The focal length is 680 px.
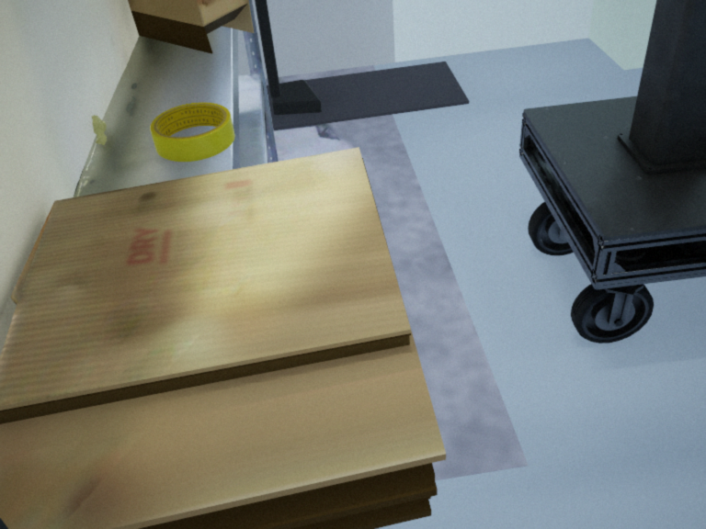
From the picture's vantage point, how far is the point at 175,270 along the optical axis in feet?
1.807

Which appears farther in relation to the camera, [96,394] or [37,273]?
[37,273]

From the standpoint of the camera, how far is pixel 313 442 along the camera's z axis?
0.433m

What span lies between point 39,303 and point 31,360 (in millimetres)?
62

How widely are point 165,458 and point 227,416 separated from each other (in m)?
0.047

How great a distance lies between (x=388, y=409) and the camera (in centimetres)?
44.9

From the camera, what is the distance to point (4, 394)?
0.460m

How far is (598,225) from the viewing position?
1378mm

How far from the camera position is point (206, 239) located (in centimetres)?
58.2

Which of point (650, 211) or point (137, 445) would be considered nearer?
point (137, 445)

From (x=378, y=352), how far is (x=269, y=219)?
176 mm

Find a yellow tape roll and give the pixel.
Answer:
(185, 120)

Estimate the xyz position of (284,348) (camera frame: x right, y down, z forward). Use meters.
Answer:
(-0.048, 0.059, 0.475)

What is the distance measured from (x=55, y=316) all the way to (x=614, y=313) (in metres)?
1.358

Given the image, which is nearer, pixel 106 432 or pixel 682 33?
pixel 106 432

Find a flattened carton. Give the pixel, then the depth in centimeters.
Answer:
(211,437), 44.2 centimeters

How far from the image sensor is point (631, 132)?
5.208ft

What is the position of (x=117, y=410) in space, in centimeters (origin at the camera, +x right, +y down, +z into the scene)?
(-16.1, 10.0, 46.6)

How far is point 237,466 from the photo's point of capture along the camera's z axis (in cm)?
42.4
